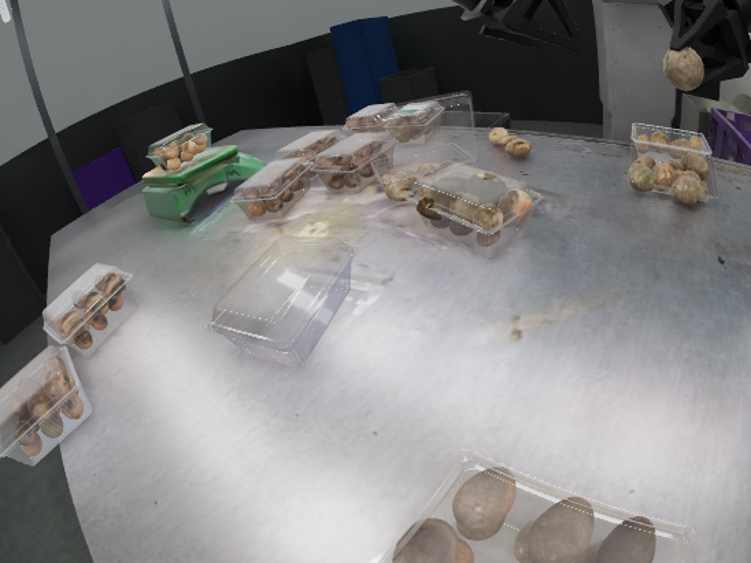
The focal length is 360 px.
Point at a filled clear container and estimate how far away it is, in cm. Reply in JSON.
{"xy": [466, 196], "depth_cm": 41.1}
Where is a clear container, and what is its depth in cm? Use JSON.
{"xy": [440, 140], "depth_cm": 49.6}
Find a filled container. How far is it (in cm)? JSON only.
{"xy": [88, 311], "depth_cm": 40.3}
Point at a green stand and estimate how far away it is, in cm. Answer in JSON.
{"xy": [165, 188], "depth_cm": 76.5}
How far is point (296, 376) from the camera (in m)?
0.332
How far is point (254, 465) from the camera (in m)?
0.250
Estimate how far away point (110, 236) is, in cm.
84.2
